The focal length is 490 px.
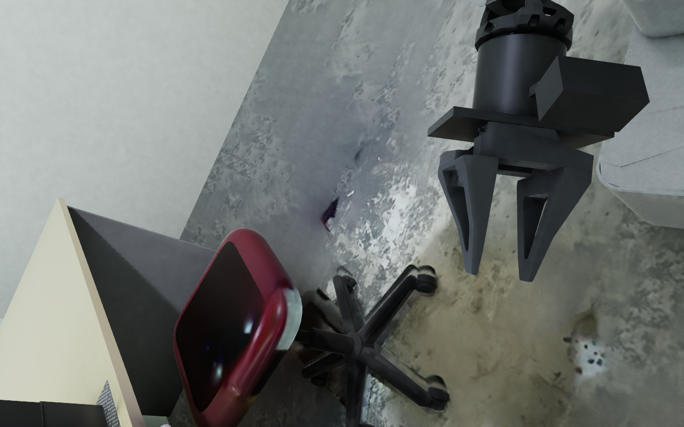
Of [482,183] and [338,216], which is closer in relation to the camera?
[482,183]

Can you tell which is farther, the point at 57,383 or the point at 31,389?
the point at 31,389

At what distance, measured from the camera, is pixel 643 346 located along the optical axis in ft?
2.991

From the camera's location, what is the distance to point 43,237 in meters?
1.612

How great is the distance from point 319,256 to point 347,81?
0.720 metres

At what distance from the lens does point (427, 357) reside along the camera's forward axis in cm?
125.1

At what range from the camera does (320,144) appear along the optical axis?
1935 mm

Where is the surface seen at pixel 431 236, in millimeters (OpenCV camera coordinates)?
(251, 64, 1369)

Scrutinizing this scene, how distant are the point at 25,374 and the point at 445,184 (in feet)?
4.253

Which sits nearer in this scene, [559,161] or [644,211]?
[559,161]

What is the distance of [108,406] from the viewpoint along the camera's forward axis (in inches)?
30.27

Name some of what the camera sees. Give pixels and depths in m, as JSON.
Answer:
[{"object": "mesh mat", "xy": [102, 400], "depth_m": 0.795}]

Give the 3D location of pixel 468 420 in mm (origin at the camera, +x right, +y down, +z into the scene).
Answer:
(290, 474, 1116)

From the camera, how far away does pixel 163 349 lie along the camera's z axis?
6.588ft

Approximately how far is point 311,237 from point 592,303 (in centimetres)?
100.2

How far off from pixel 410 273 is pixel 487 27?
1.105 m

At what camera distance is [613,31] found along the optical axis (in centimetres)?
116.2

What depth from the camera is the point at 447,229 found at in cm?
133.5
